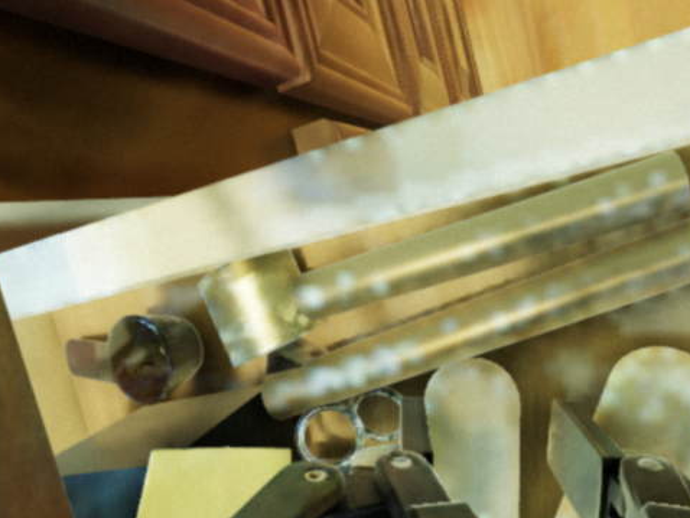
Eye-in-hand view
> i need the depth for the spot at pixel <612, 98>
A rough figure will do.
approximately 9 cm
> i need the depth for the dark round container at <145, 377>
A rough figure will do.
approximately 21 cm
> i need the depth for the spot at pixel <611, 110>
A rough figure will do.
approximately 9 cm
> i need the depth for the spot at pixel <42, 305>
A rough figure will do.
approximately 14 cm
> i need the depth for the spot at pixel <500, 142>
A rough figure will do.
approximately 10 cm
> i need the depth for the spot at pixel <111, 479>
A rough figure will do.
approximately 15 cm
